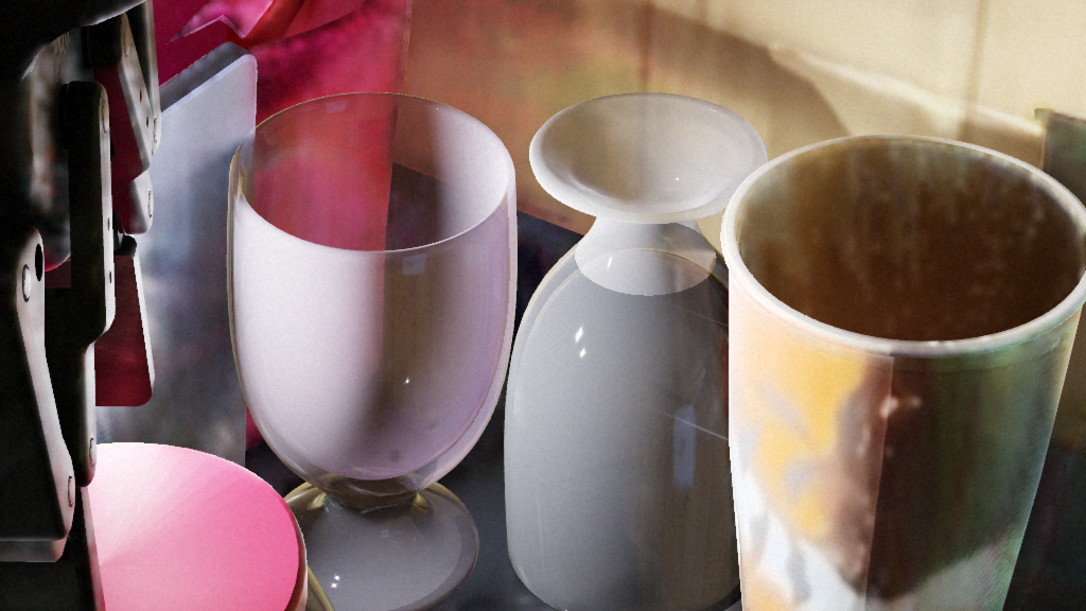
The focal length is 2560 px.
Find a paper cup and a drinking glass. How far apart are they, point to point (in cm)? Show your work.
Paper cup: pixel (929, 451), depth: about 56.1 cm
Drinking glass: pixel (365, 264), depth: about 57.4 cm
Difference across the image: about 13.1 cm
Depth difference = 57.4 - 56.1 = 1.3 cm
Distance = sqrt(difference across the image^2 + depth difference^2) = sqrt(13.1^2 + 1.3^2) = 13.2 cm
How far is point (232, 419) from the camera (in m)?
0.664
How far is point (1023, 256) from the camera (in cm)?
60.3
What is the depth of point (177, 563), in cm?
50.5
